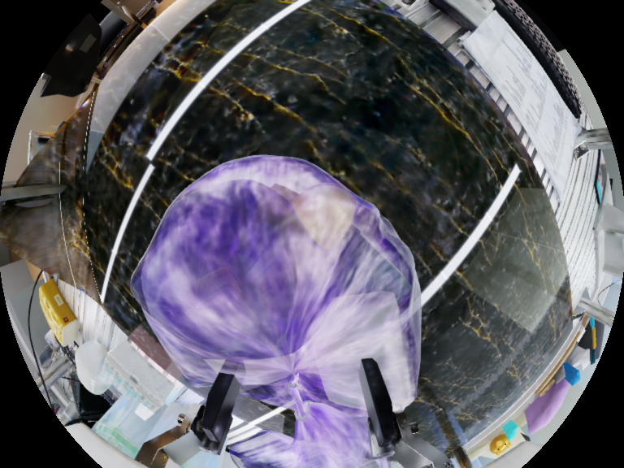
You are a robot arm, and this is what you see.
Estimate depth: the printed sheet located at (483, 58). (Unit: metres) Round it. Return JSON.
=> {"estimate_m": 0.15}
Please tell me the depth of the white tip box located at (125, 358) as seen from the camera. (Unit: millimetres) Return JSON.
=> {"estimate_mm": 205}
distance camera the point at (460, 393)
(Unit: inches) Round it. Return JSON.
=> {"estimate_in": 10}
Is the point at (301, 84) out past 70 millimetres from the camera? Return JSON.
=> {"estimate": true}
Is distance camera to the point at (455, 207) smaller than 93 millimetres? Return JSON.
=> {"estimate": false}
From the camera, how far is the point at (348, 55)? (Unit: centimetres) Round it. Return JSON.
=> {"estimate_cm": 17}
